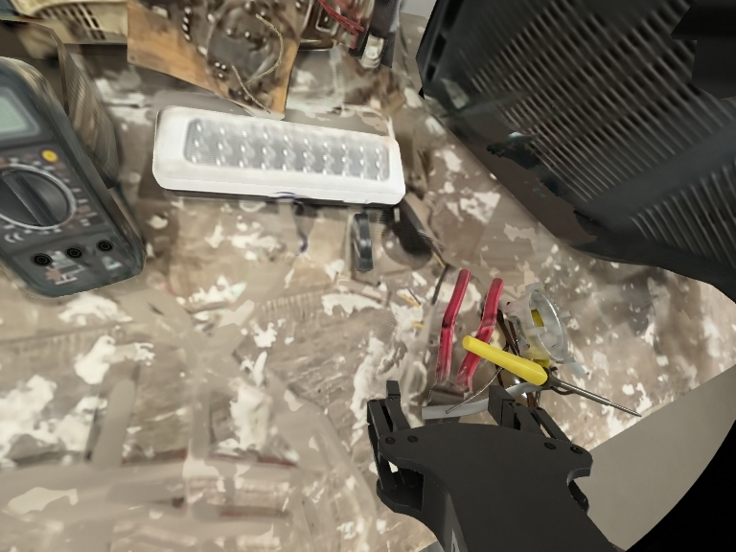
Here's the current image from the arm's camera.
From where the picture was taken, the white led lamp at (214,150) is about 27 centimeters away.
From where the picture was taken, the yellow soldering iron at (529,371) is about 29 centimeters away.
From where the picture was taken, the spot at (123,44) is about 30 centimeters away.
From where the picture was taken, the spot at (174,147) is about 26 centimeters away.
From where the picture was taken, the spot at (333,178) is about 30 centimeters away.
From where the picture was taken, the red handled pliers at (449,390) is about 30 centimeters away.
